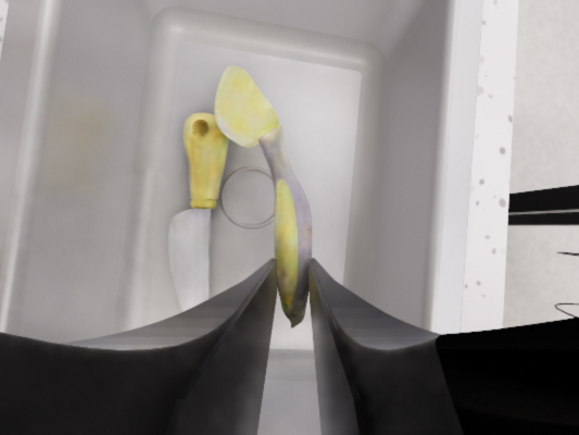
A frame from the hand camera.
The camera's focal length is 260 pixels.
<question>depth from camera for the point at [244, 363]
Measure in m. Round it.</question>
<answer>0.06m</answer>
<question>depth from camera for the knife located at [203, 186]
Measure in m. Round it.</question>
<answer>0.16m</answer>
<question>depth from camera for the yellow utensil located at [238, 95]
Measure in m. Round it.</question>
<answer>0.13m</answer>
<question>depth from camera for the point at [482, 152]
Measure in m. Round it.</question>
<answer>0.11m</answer>
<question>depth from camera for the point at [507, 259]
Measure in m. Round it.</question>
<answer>0.76m</answer>
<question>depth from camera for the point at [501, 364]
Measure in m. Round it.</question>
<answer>0.03m</answer>
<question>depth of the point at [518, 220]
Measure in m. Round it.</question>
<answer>0.70m</answer>
